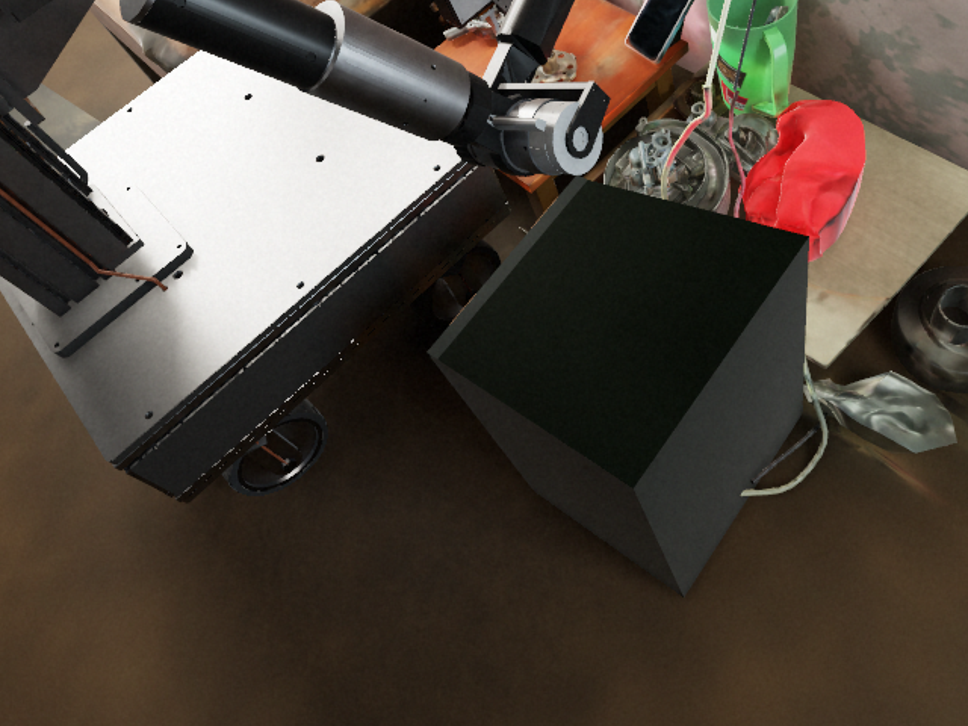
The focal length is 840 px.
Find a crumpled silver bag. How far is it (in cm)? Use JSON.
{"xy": [878, 406], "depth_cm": 104.2}
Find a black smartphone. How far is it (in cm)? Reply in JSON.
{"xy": [666, 3], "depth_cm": 127.3}
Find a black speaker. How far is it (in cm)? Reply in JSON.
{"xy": [610, 387], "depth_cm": 75.2}
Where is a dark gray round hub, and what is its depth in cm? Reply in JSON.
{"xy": [935, 335], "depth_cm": 108.9}
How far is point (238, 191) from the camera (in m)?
1.049
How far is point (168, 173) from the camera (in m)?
1.097
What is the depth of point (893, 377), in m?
1.072
